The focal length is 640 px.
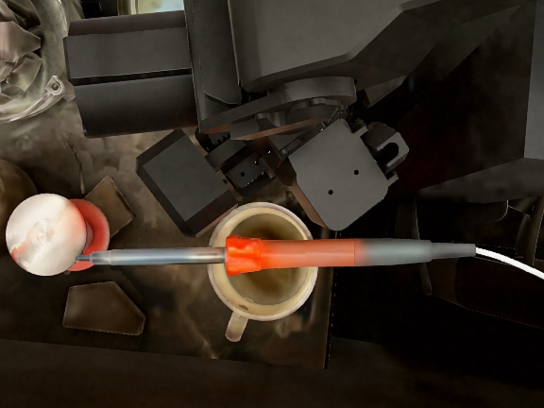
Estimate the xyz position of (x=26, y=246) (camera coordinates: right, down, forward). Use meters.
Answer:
(-0.168, 0.029, 0.447)

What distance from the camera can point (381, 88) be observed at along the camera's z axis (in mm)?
419

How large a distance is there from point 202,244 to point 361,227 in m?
0.872

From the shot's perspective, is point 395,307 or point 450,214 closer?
point 450,214

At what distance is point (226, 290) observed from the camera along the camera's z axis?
456 mm

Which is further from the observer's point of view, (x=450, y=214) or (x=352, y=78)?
(x=450, y=214)

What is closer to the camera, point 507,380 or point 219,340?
point 219,340

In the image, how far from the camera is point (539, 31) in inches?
20.54

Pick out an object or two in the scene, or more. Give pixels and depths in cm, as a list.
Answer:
- dark offcut (111,315): 50.0 cm
- red spool (42,223): 44.7 cm
- orange handled soldering iron (250,258): 41.2 cm
- small metal plate (114,206): 51.3 cm

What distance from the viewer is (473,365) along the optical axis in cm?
126.8

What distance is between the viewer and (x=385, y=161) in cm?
38.3

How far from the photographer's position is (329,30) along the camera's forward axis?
21.9 centimetres

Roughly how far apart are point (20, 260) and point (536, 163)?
0.419 metres

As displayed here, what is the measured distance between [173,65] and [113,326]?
278mm

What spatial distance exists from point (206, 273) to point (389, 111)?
93.6 centimetres

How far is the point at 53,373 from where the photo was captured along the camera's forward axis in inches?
28.66

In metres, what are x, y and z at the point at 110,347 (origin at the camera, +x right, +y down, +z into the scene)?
(-0.128, 0.113, 0.514)

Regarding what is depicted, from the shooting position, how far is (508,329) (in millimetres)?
1128
